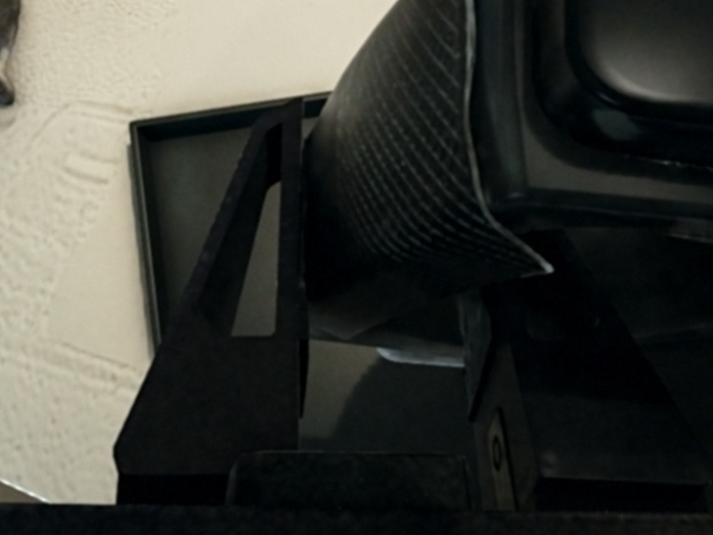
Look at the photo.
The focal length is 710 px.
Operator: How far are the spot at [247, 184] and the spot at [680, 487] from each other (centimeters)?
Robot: about 6.3 centimetres
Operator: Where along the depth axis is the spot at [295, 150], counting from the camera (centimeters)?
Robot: about 10.4 centimetres
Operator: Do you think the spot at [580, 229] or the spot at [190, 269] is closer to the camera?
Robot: the spot at [580, 229]
